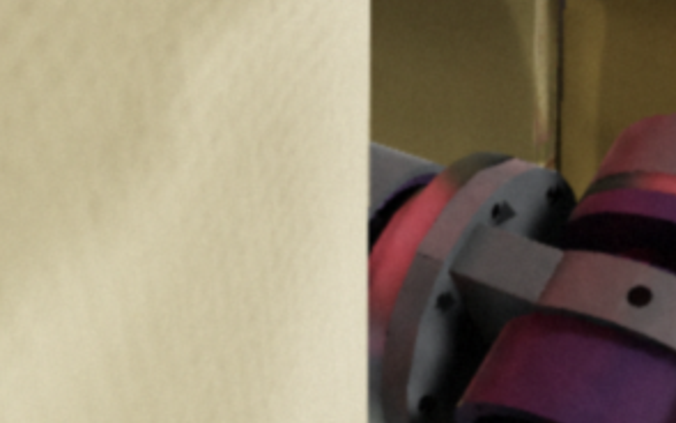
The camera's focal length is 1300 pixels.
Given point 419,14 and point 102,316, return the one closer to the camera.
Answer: Point 102,316.
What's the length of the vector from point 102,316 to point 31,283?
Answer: ~1.3 cm.
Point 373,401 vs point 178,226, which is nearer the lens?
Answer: Point 178,226.
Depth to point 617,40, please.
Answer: ~73.6 cm.
